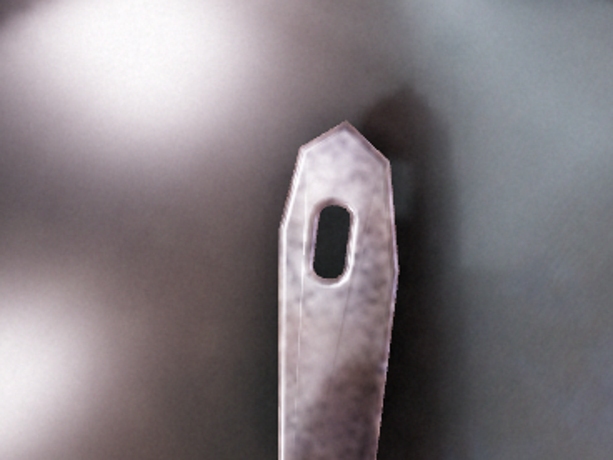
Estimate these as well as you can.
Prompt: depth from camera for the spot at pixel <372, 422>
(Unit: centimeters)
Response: Around 8.8 cm.

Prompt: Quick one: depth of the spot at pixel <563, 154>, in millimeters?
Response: Around 96 mm.

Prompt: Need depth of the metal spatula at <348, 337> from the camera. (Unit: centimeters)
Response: Around 8.7 cm.

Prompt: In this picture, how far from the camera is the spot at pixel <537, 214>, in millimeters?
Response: Around 98 mm.

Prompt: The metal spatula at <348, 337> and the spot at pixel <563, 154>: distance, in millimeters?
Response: Around 53 mm.

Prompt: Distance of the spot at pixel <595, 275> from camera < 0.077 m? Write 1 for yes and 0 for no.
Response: 0

